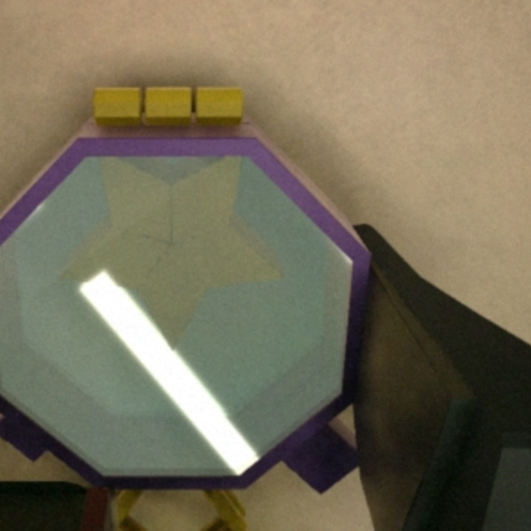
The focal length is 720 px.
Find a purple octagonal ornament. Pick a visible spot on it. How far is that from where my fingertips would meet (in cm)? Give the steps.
Where the fingertips would meet: pixel (171, 289), depth ≈ 16.8 cm
Purple octagonal ornament: pixel (117, 299), depth ≈ 14.4 cm
Forward = object depth - fingertip depth = 14.4 - 16.8 = -2.4 cm
Right of the fingertips ≈ -1.0 cm
Down from the fingertips ≈ 0.1 cm
Total distance = √(forward² + right² + down²) = √((-2.4)² + (-1.0)² + 0.1²) = 2.6 cm
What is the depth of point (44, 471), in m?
0.20
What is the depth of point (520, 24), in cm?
15.2
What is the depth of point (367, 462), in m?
0.14
